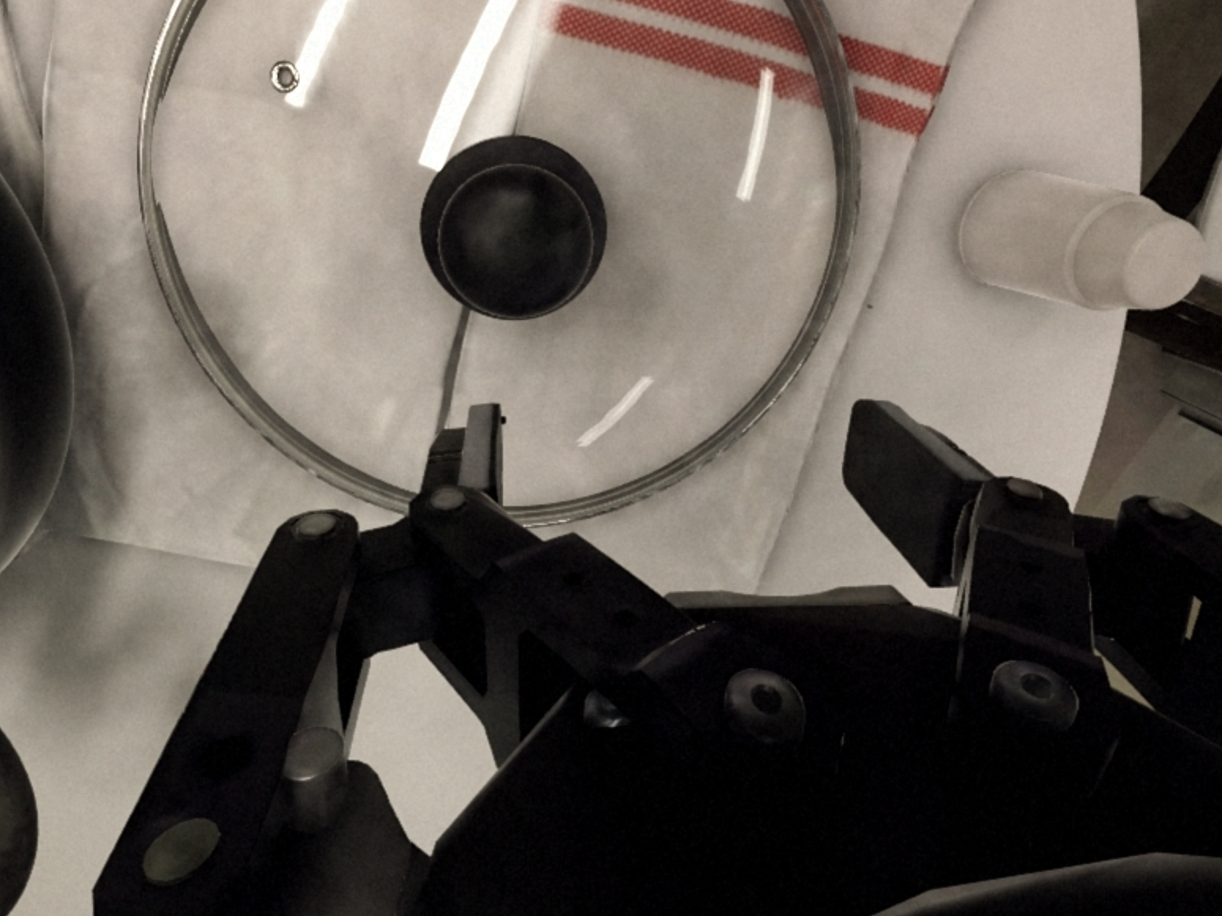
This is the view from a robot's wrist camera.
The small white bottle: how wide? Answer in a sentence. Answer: The span of the small white bottle from edge to edge is 1.5 inches.
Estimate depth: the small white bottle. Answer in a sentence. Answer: As far as I can tell, the small white bottle is 9.3 inches from the camera.
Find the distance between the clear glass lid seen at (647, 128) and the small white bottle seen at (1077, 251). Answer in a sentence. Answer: The estimated distance from the small white bottle seen at (1077, 251) to the clear glass lid seen at (647, 128) is 5.5 inches.
